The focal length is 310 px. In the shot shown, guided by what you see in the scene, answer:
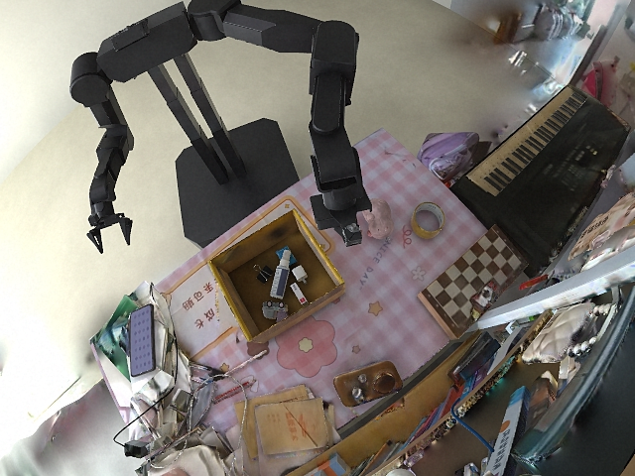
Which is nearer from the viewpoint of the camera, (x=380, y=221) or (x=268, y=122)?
(x=380, y=221)

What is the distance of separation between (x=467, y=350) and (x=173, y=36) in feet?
3.429

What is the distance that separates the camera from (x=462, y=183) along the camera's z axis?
2.656 ft

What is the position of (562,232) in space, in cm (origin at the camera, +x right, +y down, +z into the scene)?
(65.6, -1.5, 65.4)

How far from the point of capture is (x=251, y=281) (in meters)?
0.764

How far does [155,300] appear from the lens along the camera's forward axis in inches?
30.02

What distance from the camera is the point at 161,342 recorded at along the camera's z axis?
0.681 meters

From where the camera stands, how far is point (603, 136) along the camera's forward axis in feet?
2.528

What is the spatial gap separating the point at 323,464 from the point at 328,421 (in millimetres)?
103

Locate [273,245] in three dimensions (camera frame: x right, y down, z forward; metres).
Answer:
(-0.114, 0.019, 0.794)

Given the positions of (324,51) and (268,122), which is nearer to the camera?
(324,51)

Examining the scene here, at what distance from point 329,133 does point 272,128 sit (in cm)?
119.5

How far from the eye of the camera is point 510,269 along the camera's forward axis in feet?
2.190

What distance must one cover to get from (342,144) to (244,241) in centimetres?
34.1

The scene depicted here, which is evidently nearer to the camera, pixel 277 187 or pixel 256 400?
pixel 256 400

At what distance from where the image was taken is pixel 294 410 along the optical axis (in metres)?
0.630

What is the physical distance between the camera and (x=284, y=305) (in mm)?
699
